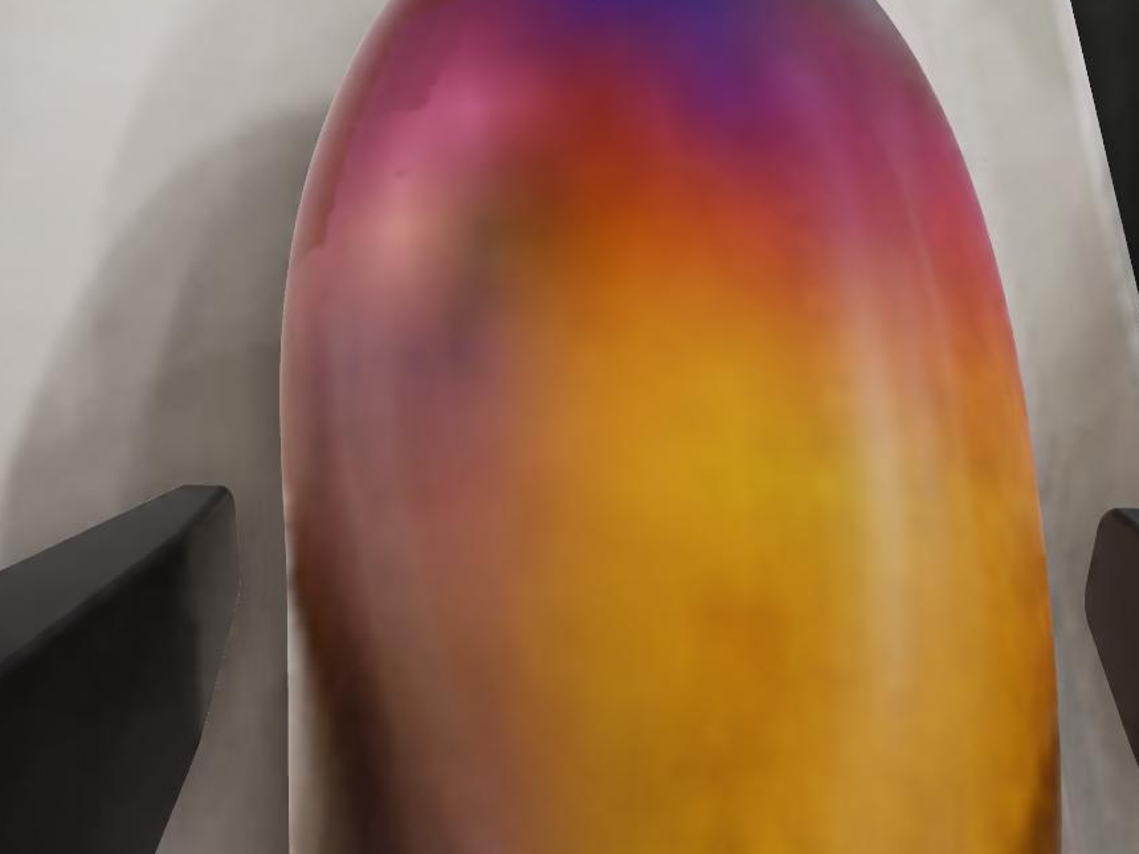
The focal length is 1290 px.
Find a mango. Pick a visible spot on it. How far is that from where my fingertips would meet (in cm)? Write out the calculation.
Where the fingertips would meet: pixel (664, 554), depth ≈ 11.1 cm
Mango: pixel (586, 131), depth ≈ 9.5 cm
Forward = object depth − fingertip depth = 9.5 − 11.1 = -1.6 cm
Right of the fingertips ≈ -0.7 cm
Down from the fingertips ≈ -3.3 cm
Total distance = √(forward² + right² + down²) = √((-1.6)² + (-0.7)² + (-3.3)²) = 3.7 cm
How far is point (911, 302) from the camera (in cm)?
9.3
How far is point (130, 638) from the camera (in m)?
0.087
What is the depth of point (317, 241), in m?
0.098
